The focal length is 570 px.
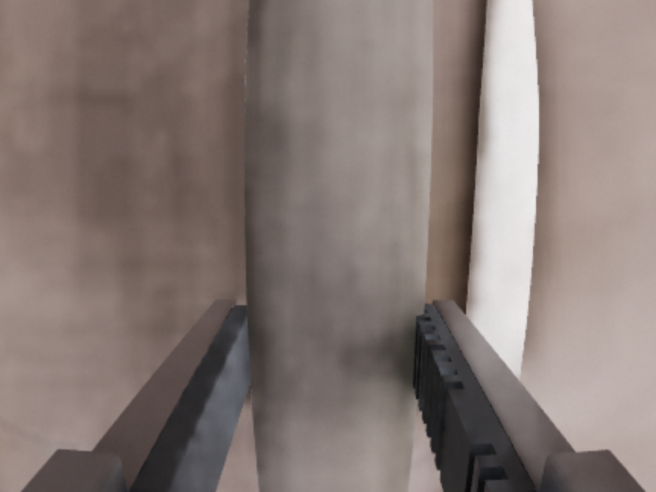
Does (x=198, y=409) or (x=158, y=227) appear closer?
(x=198, y=409)

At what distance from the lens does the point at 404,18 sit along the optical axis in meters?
0.08

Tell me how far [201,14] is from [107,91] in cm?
2.9

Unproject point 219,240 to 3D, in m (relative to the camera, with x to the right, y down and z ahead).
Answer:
(-0.026, -0.001, 0.136)

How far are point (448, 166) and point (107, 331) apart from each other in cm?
9.6

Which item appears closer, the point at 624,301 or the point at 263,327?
the point at 263,327

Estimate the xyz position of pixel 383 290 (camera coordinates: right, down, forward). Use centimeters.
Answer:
(0.8, 0.7, 8.4)

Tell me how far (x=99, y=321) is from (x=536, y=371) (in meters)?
0.12

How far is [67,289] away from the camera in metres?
0.14

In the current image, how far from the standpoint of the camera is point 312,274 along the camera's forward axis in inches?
3.29

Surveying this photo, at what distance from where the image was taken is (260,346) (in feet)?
0.28

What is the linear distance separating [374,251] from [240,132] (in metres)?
0.06

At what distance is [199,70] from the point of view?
0.421 ft

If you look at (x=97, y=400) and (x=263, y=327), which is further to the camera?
(x=97, y=400)

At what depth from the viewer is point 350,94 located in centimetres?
7.9

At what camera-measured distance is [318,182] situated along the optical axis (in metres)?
0.08

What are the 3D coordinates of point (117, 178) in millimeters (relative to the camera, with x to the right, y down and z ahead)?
(-51, -17, 133)

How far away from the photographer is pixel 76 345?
14.2 cm

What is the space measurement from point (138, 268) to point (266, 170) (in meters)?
0.07

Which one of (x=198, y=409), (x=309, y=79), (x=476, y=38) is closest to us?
(x=198, y=409)

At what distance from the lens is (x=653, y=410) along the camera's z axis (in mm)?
144

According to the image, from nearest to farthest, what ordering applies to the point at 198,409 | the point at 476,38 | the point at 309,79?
the point at 198,409
the point at 309,79
the point at 476,38

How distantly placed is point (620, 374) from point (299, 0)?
0.13 meters
